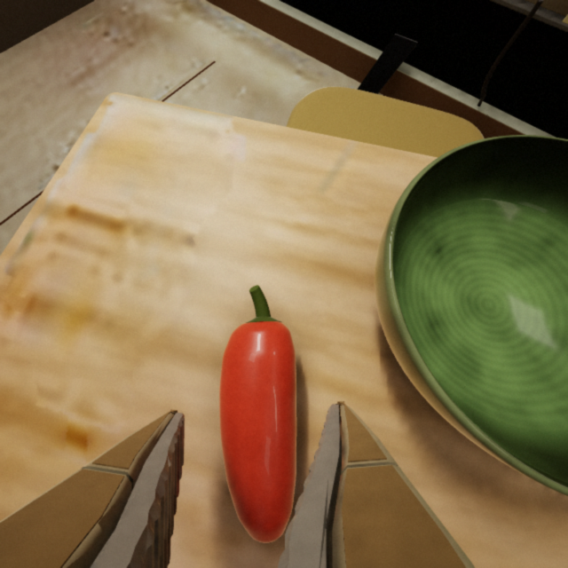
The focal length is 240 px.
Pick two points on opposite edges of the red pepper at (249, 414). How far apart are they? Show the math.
Real span ≈ 4.2 cm
Edge pixels: (219, 414), (296, 414)
Apparent span = 296 − 219 = 77 px
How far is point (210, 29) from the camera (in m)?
0.999
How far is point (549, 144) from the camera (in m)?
0.147
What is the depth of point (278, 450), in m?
0.122
